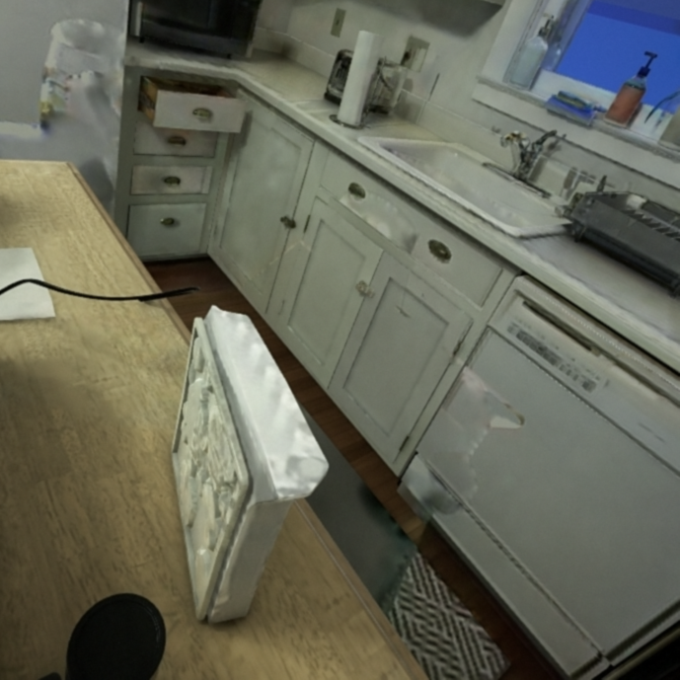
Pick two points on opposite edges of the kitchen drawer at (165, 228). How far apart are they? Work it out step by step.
Actual size ≈ 34.7 cm
Opposite edges: (126, 230), (202, 228)
Size in pixels = √((202 − 126)² + (230 − 228)²) = 76 px
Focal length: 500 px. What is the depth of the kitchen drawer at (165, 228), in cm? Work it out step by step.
Distance = focal length × actual size ÷ size in pixels = 500 × 34.7 ÷ 76 = 228.3 cm
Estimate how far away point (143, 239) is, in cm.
216.4
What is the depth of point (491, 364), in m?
1.239
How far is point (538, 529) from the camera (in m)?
1.195
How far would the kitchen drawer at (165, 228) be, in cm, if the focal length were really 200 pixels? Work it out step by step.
Distance = focal length × actual size ÷ size in pixels = 200 × 34.7 ÷ 76 = 91.3 cm
